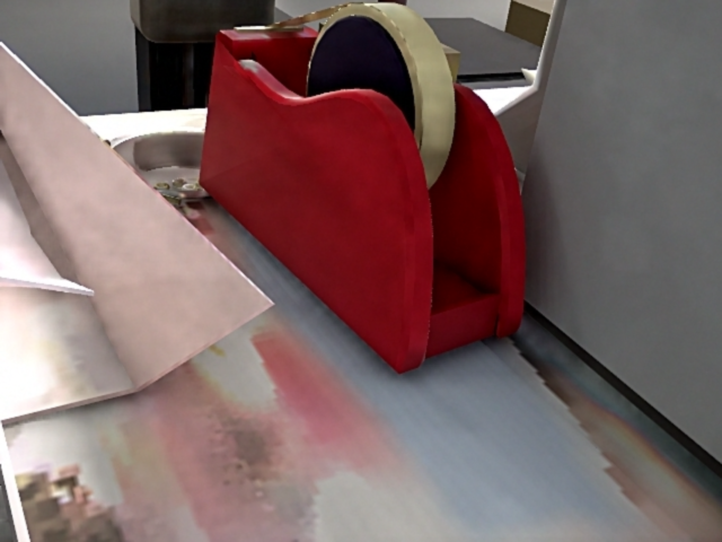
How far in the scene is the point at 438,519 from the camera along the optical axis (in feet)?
0.805

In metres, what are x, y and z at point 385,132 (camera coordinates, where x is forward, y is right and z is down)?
(0.289, 0.009, -0.054)

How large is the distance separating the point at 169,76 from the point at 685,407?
0.904 m

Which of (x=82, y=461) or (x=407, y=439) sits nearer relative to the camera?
(x=82, y=461)

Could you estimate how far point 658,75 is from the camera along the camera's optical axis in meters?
0.268

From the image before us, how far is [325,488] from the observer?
0.826 feet

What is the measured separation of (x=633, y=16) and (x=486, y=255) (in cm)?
11.2

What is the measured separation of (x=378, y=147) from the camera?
0.293 m

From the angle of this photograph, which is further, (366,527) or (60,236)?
(60,236)

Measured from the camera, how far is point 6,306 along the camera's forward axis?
0.315 m

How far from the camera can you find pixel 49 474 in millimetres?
244

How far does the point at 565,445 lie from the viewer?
283 mm

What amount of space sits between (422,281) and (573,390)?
0.082 metres

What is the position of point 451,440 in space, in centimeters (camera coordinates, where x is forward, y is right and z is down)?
(27.8, 3.4, 6.4)

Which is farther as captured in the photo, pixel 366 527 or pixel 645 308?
pixel 645 308

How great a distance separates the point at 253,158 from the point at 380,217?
10.5 cm

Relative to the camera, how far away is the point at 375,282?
30.7cm
